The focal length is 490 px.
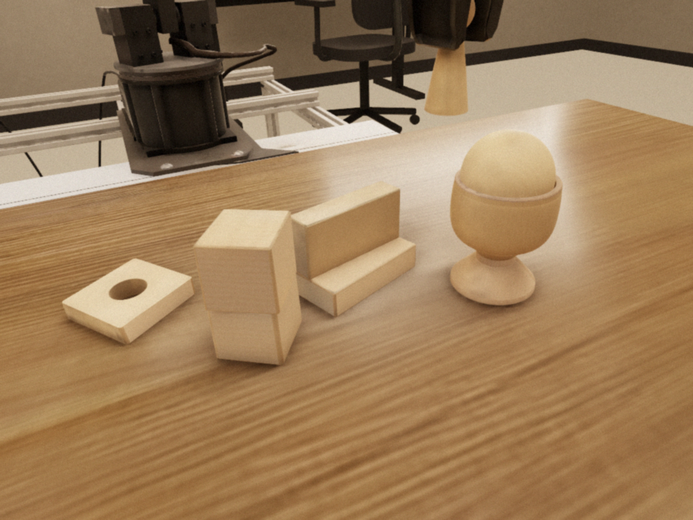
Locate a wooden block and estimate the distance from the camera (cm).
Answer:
(356, 232), 24.2 cm

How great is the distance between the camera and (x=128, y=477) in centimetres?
16.4

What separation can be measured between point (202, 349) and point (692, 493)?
0.187 meters

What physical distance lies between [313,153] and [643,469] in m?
0.339

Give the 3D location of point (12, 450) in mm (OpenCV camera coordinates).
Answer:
(-120, 69, 175)

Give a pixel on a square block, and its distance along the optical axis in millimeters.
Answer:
(137, 277), 250 millimeters

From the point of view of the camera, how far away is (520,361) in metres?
0.203

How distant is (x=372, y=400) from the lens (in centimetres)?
18.8

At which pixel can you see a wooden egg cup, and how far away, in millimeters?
(500, 234), 212 millimeters

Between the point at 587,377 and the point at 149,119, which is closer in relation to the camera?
the point at 587,377

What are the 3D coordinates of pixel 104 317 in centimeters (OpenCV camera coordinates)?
(-11.0, 2.6, 22.2)

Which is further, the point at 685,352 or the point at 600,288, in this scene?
the point at 600,288

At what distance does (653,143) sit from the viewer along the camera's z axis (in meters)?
0.418

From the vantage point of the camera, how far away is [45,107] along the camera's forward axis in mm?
730

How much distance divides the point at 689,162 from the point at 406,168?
0.218 m

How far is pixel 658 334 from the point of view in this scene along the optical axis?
0.701 feet

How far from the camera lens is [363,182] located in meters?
0.370

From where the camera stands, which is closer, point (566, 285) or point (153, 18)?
point (566, 285)

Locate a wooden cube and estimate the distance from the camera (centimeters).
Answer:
[236,281], 18.3 centimeters

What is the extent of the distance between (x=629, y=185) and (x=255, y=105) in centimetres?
47.0

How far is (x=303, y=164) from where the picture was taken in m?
0.407
